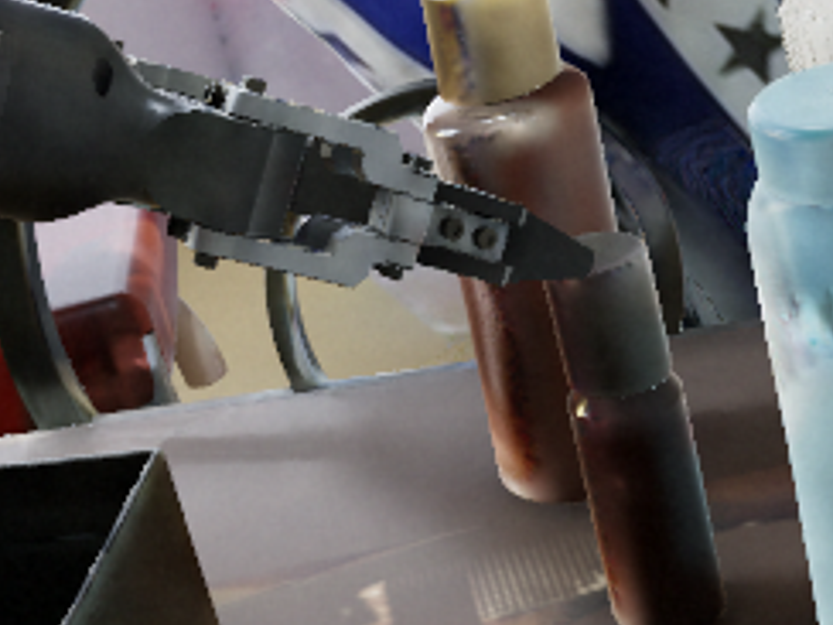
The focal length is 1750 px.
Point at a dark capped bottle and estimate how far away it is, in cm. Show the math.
Pixel: (633, 445)
Opposite edges: (594, 522), (705, 498)
Apparent size = √((705 − 594)² + (522 − 498)²) = 114 px
Actual size ≈ 3.1 cm
Distance from the camera = focal length × actual size ÷ apparent size = 1750 × 3.1 ÷ 114 = 47.6 cm
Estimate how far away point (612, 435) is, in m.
0.474
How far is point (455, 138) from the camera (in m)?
0.542
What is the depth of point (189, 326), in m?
1.819
